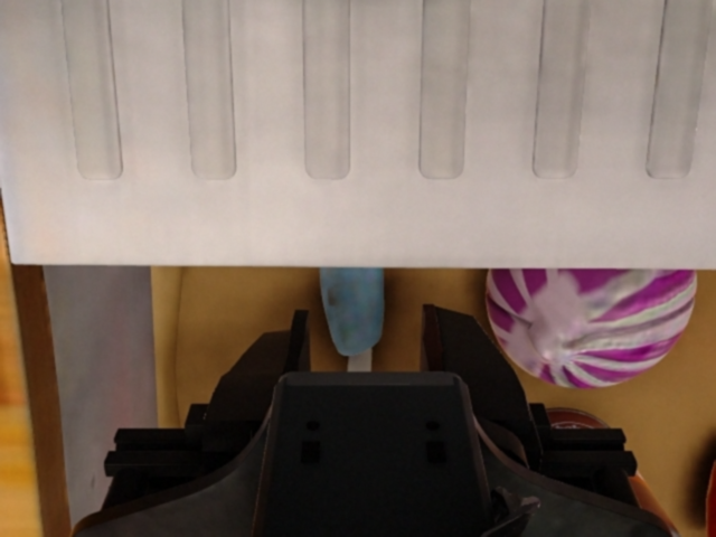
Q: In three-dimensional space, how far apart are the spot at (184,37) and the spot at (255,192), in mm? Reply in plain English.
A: I'd say 26 mm.
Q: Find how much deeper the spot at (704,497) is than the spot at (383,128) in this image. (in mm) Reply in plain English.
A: by 119 mm
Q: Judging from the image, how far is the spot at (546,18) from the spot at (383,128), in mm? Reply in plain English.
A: I get 29 mm.
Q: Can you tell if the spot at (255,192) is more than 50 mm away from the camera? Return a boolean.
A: True
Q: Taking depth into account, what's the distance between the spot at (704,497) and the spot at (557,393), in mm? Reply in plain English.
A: Best guess: 57 mm.
